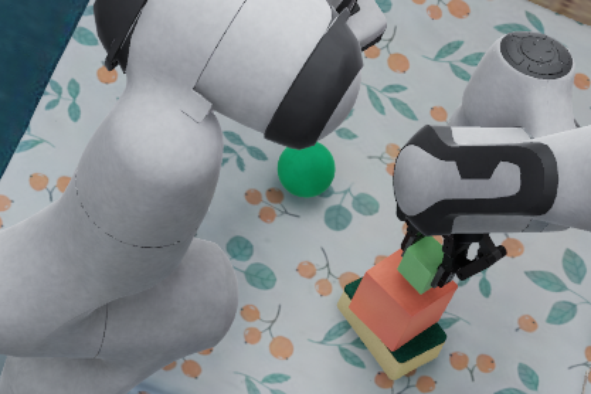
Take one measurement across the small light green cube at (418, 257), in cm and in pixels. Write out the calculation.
Physical size: about 3.9 cm
Endpoints: (408, 246), (434, 274)
Size in the image = sqrt((434 - 408)^2 + (274 - 246)^2) = 38 px
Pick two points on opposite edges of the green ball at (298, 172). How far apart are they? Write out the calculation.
Physical size: about 6.3 cm
Endpoints: (278, 176), (335, 165)
Size in the image = sqrt((335 - 278)^2 + (176 - 165)^2) = 58 px
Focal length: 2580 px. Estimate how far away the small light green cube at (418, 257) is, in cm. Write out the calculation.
Depth = focal length * physical size / size in the image = 2580 * 3.9 / 38 = 264.8 cm
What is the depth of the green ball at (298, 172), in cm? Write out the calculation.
Depth = focal length * physical size / size in the image = 2580 * 6.3 / 58 = 280.2 cm
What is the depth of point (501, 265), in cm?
280.7
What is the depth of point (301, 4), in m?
1.979
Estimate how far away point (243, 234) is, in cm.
274.2
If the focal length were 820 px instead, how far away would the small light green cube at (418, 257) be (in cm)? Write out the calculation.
Depth = focal length * physical size / size in the image = 820 * 3.9 / 38 = 84.2 cm
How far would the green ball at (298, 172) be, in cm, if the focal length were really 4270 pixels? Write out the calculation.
Depth = focal length * physical size / size in the image = 4270 * 6.3 / 58 = 463.8 cm
